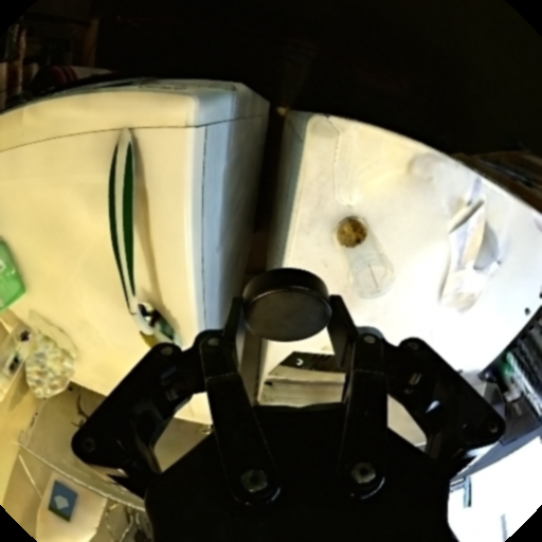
What depth does the camera see the white appliance near 159,111 at, in centimeters? Digits only.
15.0
distance from camera to the white cloth near 465,296, in centimeters? Digits only.
34.1
Estimate how far the white cloth near 465,296 lies from the scrub brush near 123,237 in the physical scene. [centimeters] Digits only.
50.0
Measure how far the black round cap near 279,299 and the point at 53,237 are from each other. [centimeters] Digits only.
30.6
Give me the range from the camera to the point at 235,347. [centimeters] Digits only.
10.1
